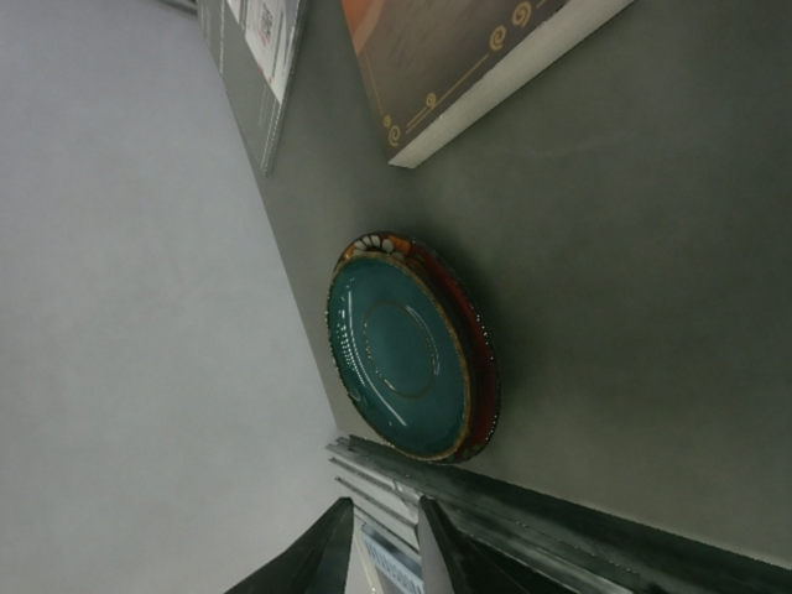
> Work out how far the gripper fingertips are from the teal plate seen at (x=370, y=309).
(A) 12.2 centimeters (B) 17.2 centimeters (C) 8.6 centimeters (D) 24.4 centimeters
(A)
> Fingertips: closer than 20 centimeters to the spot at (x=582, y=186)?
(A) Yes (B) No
(A)
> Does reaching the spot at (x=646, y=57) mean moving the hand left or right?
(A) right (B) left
(A)
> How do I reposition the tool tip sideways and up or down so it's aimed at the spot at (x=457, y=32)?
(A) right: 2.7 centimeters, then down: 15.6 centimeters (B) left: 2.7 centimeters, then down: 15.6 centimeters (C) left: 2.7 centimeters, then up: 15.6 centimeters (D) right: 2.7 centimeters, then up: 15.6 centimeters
(D)
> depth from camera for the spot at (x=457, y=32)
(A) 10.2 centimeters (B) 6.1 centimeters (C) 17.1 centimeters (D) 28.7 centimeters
(A)
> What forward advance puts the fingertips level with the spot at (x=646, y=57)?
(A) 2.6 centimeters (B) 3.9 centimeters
(B)
